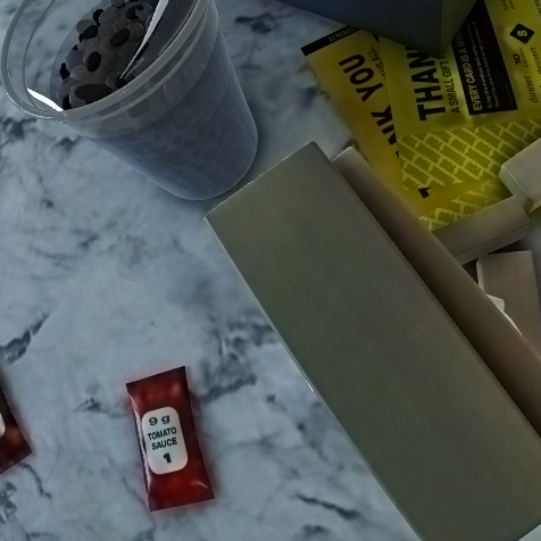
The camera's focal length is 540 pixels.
For pixel (360, 440) and the red sachet at (165, 474), whose distance to the camera is larger?
red sachet at (165, 474)
Need depth of the clear plastic cup at (148, 119) from the camera. In metres, please.
0.189
In this picture, how far from the camera is the yellow packets at (431, 99) in metres?
0.261
Is the brown rectangular block at (390, 361) out past 0.04 m from the camera?
yes
what is distance of pixel (342, 248) to the camera
In metres, please.
0.087
